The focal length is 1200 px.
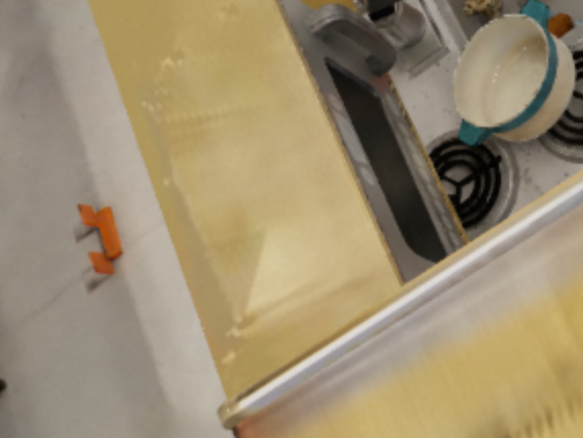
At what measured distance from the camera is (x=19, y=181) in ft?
8.458

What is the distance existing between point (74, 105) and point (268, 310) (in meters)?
1.736

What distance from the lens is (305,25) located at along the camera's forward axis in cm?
98.4

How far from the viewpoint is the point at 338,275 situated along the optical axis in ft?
2.808

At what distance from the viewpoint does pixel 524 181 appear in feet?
4.137

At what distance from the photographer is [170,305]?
2.258 meters

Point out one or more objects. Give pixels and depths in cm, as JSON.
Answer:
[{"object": "orange bracket", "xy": [109, 234], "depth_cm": 237.5}, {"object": "spotted beige plush toy", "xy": [479, 3], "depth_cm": 138.2}, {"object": "white pot", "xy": [508, 72], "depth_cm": 129.4}]

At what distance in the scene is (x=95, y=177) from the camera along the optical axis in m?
2.454

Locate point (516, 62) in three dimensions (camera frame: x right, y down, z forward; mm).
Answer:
(243, -170, 1289)

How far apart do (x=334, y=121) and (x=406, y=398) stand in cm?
23.5

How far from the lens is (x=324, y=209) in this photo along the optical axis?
877 mm

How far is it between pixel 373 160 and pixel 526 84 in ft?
1.245

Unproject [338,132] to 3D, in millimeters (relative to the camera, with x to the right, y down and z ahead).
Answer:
(36, -65, 904)

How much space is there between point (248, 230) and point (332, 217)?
2.94 inches

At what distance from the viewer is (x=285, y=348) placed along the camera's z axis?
866mm
